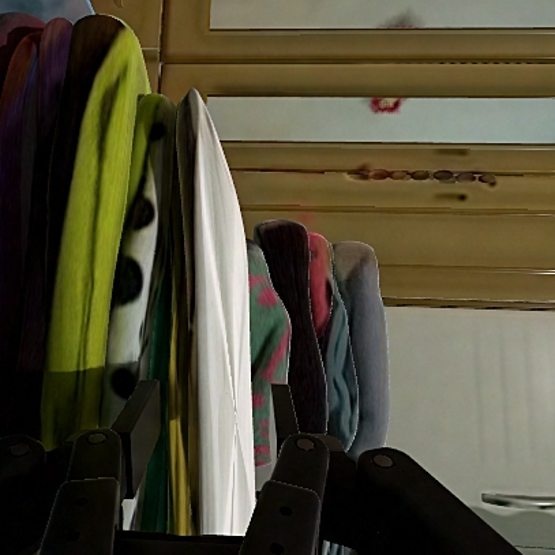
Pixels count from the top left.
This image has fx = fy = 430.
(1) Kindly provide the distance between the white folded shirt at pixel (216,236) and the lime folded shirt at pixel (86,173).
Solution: 3.0 inches
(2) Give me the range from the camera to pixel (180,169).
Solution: 7.3 inches
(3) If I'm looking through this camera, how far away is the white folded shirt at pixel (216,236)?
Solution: 8.9 inches
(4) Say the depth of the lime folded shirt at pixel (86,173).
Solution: 6.6 inches
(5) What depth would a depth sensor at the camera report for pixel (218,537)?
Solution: 3.3 inches
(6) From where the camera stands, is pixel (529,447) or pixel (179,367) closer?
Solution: pixel (179,367)
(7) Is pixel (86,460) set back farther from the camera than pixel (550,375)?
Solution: no
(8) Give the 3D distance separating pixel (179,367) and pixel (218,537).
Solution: 4.2 inches
